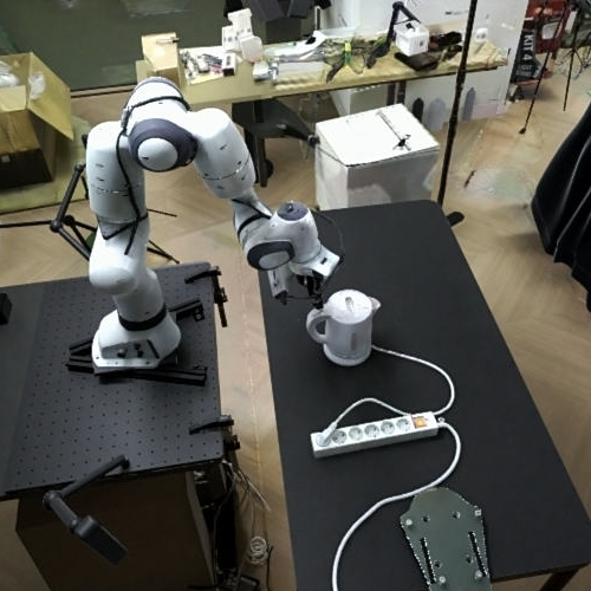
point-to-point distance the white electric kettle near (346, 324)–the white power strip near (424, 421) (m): 0.32
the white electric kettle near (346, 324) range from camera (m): 1.60
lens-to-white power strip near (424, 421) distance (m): 1.55
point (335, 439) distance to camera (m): 1.54
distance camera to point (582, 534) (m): 1.38
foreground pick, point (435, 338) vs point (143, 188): point (143, 188)
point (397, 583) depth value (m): 1.33
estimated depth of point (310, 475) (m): 1.50
